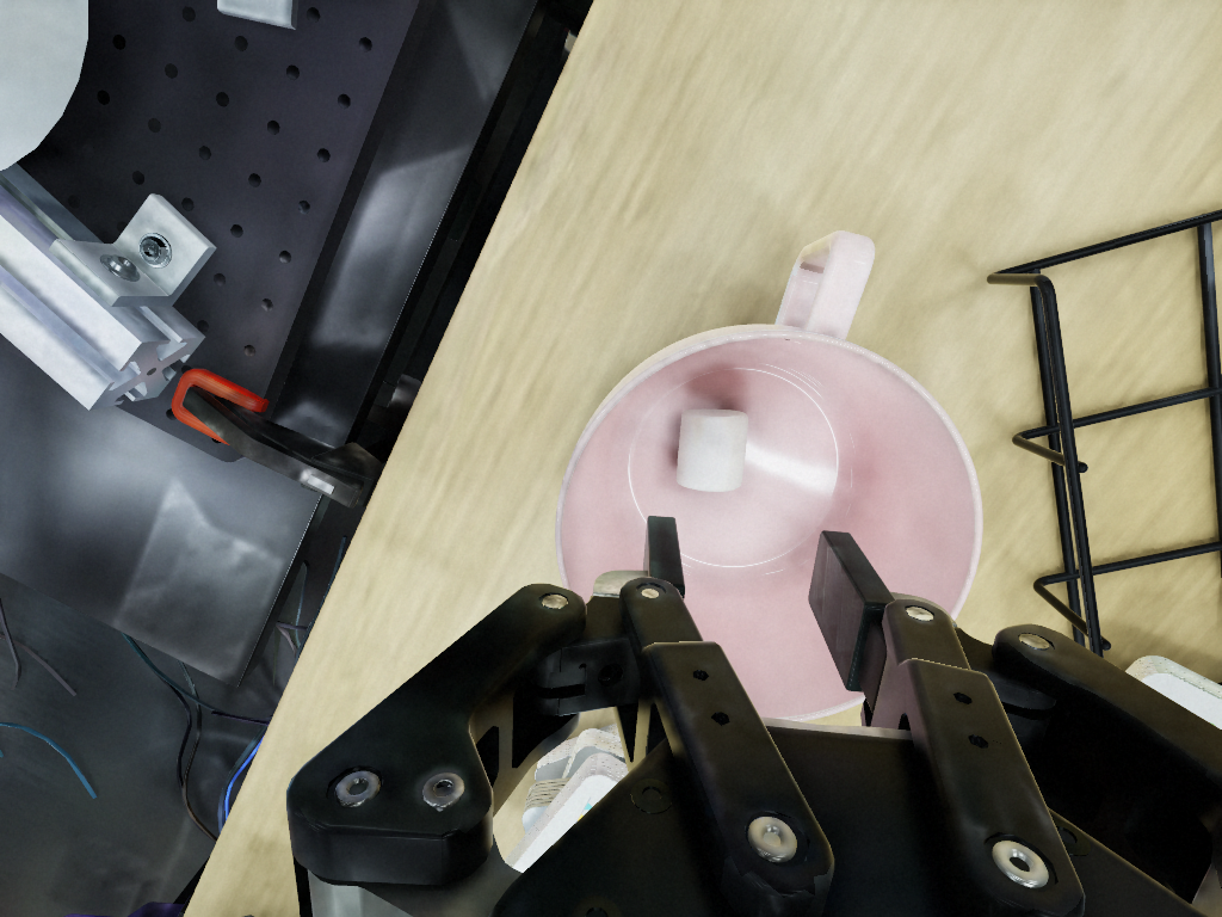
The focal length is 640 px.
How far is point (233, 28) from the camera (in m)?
0.280
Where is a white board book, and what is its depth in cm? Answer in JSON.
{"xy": [539, 792], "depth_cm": 28.7}
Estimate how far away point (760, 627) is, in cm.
25.6
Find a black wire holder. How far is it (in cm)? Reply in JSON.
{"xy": [1047, 356], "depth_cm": 25.1}
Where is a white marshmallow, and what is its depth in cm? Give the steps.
Pixel: (716, 448)
Endpoints: (708, 491), (715, 409)
Apparent size = sqrt((715 - 708)^2 + (491 - 409)^2) = 82 px
Actual size: about 3.3 cm
Distance from the camera = focal length * actual size / apparent size = 640 * 3.3 / 82 = 25.8 cm
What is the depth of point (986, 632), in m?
0.286
